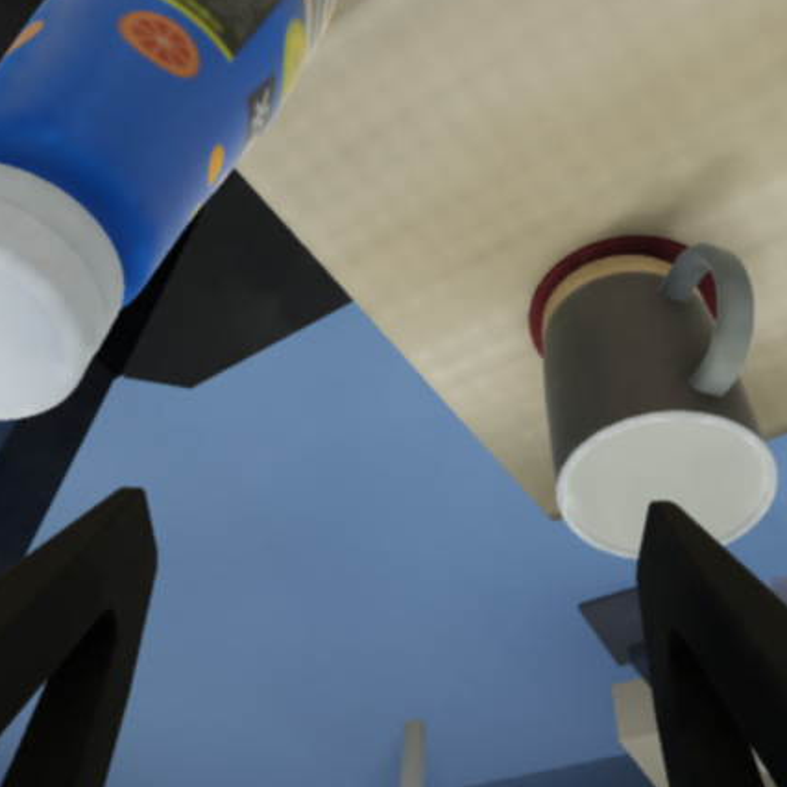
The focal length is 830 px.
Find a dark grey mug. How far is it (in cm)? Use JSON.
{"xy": [664, 381], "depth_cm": 29.5}
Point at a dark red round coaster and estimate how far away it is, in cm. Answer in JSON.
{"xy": [558, 274], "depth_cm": 37.6}
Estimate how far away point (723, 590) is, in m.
0.083
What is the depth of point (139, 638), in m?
0.107
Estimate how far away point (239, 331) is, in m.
1.039
